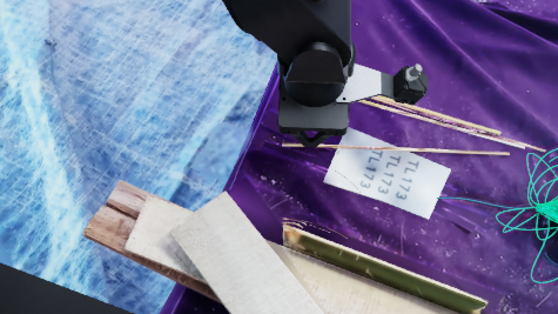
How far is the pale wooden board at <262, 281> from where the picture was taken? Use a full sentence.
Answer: The z-distance from the camera to the pale wooden board at <262, 281> is 731 millimetres.
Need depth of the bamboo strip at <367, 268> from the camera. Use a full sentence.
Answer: The distance from the camera to the bamboo strip at <367, 268> comes out to 747 millimetres.
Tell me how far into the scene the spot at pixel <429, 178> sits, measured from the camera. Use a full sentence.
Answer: The camera is separated from the spot at pixel <429, 178> by 831 millimetres.
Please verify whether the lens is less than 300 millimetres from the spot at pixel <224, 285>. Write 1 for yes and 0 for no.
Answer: 0
